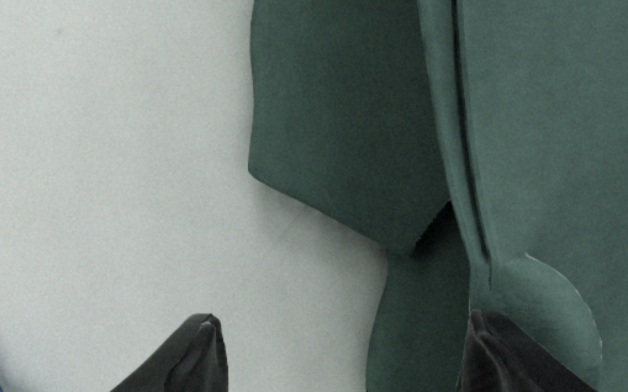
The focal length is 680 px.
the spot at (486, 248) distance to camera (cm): 11.4
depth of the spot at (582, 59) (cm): 13.7
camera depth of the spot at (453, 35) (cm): 11.8
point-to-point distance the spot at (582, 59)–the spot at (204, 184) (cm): 16.5
